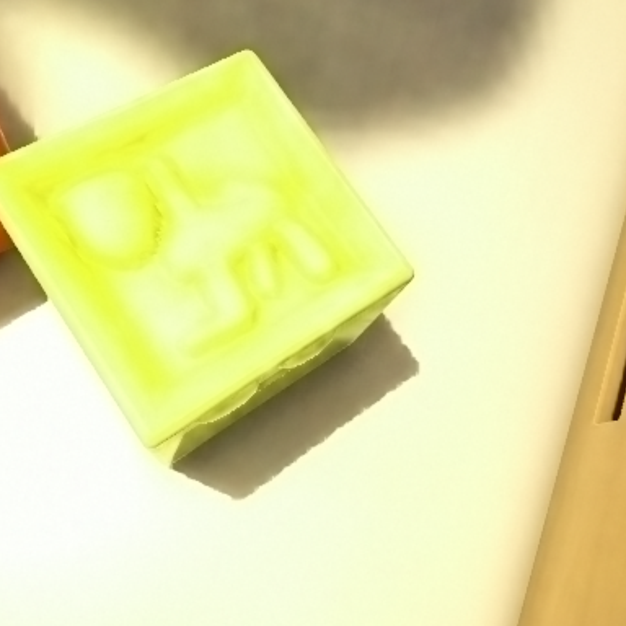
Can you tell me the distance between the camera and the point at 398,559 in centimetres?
15.3

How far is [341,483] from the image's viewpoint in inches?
6.11

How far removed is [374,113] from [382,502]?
4.14 inches

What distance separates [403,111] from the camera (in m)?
0.185

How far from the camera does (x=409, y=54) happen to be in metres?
0.190

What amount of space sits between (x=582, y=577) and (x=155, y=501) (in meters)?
0.092

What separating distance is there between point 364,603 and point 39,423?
8.3 centimetres

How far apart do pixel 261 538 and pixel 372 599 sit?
29 mm

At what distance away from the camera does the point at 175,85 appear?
116 millimetres

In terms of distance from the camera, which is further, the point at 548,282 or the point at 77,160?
the point at 548,282

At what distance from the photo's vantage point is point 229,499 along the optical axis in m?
0.150

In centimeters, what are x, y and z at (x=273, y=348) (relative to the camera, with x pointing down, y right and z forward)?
(0.6, -0.6, 10.7)

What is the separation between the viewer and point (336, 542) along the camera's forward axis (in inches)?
5.97

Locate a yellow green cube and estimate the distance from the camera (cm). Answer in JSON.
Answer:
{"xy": [170, 209], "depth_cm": 11.2}

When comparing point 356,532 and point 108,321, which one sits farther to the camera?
point 356,532

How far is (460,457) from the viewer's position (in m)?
0.161

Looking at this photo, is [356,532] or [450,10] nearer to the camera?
[356,532]

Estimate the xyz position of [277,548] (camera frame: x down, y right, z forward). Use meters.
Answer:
(0.053, -0.008, 0.149)
